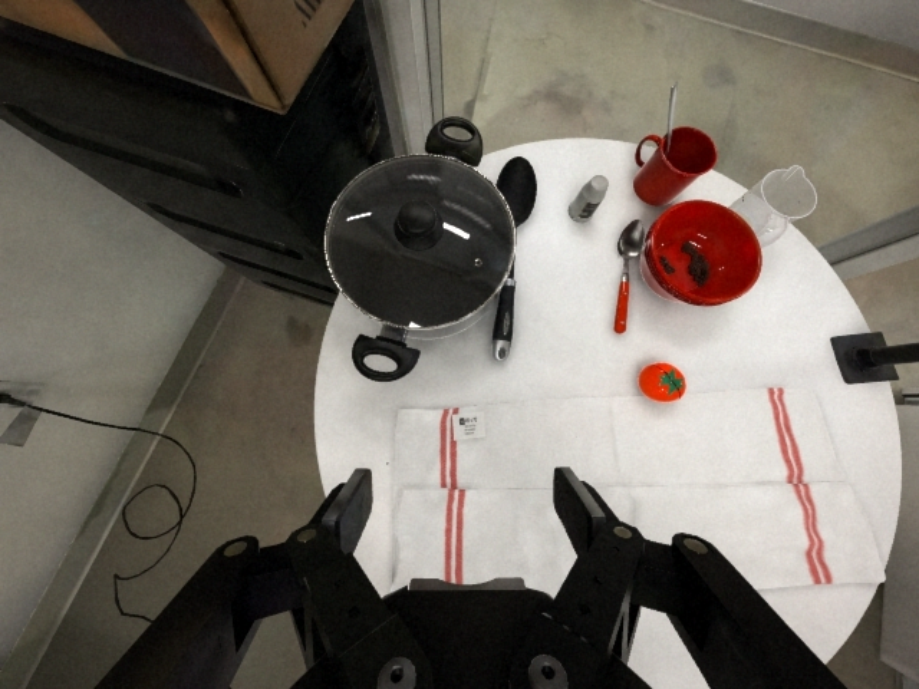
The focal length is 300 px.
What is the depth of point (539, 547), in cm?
41.5
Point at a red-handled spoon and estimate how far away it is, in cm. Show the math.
Position in the image: (632, 238)
Endpoints: (613, 329), (635, 219)
Span in pixels = √((635 − 613)² + (329 − 219)²) = 112 px
True span ≈ 18.8 cm
Depth = focal length × true span ÷ span in pixels = 300 × 18.8 ÷ 112 = 50.4 cm
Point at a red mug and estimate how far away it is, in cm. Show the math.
Position in the image: (672, 178)
Endpoints: (647, 135), (689, 185)
Span in pixels = √((689 − 647)² + (185 − 135)²) = 65 px
True span ≈ 10.7 cm
Depth = focal length × true span ÷ span in pixels = 300 × 10.7 ÷ 65 = 49.4 cm
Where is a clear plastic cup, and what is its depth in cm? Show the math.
Position in the image: (773, 214)
Endpoints: (759, 181), (792, 221)
Span in pixels = √((792 − 759)² + (221 − 181)²) = 52 px
True span ≈ 7.5 cm
Depth = focal length × true span ÷ span in pixels = 300 × 7.5 ÷ 52 = 43.3 cm
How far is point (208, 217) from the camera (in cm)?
60.8
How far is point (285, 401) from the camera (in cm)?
115.9
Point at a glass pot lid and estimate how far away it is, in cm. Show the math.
Position in the image: (454, 251)
Endpoints: (324, 241), (515, 241)
Span in pixels = 515 − 324 = 191 px
True span ≈ 24.4 cm
Depth = focal length × true span ÷ span in pixels = 300 × 24.4 ÷ 191 = 38.3 cm
